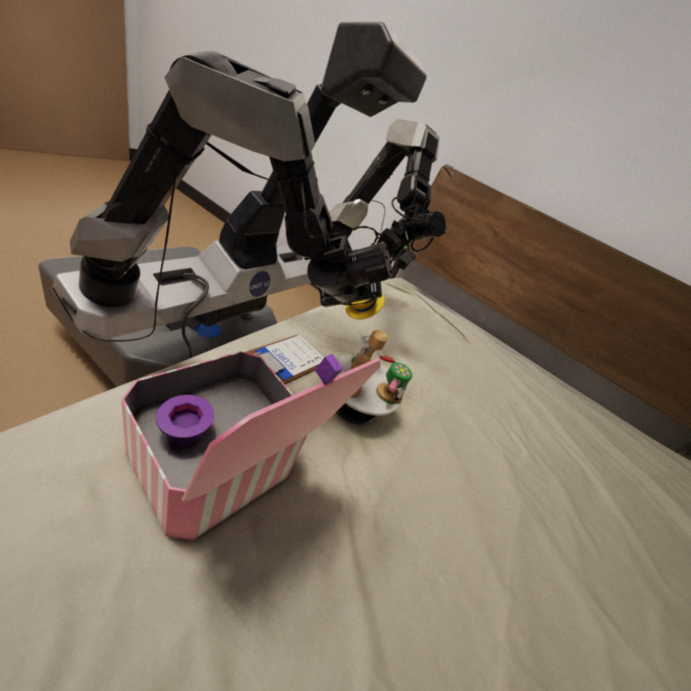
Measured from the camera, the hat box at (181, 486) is 43.3 centimeters away.
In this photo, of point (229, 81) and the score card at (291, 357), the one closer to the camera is point (229, 81).
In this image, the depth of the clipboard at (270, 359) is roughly 76.3 centimeters.
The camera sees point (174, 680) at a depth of 35.3 centimeters.
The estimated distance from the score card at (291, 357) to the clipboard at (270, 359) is 6.2 centimeters.
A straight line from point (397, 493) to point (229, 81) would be 67.5 centimeters long.
